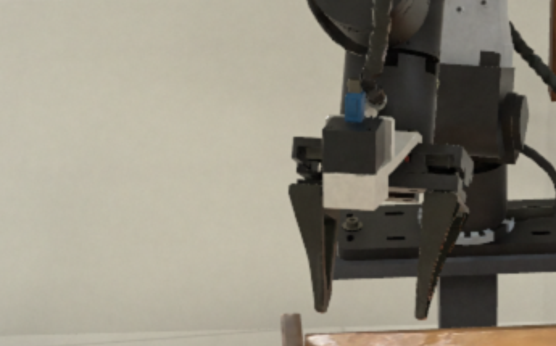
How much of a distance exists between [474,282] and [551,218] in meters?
0.08

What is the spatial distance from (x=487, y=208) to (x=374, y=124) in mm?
384

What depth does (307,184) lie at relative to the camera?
40.97 inches

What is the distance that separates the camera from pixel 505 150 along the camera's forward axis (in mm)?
1281

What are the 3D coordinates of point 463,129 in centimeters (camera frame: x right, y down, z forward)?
(13.3, -3.1, 125.4)

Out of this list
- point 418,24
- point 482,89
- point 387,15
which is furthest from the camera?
point 482,89

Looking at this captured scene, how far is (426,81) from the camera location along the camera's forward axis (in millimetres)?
1030

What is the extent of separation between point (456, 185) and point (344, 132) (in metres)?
0.10

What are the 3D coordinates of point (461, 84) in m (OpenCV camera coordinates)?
(0.131, -0.063, 1.250)

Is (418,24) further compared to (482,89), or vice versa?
(482,89)

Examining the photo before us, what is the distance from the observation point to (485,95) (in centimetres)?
124.6

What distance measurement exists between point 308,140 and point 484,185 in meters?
0.31

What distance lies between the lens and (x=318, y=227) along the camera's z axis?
3.350 feet

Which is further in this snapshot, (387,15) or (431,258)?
(431,258)

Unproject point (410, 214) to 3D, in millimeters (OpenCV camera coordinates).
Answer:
(103, 33, 1364)

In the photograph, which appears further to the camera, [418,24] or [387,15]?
[418,24]

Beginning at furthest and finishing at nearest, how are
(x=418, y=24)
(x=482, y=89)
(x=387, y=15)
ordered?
(x=482, y=89)
(x=418, y=24)
(x=387, y=15)

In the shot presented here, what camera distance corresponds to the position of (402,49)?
3.367 ft

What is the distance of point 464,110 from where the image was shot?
4.103 feet

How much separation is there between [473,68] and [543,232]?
15.9 cm

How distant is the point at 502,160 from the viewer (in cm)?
129.1

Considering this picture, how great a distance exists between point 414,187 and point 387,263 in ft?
1.05

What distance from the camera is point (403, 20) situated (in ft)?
3.21
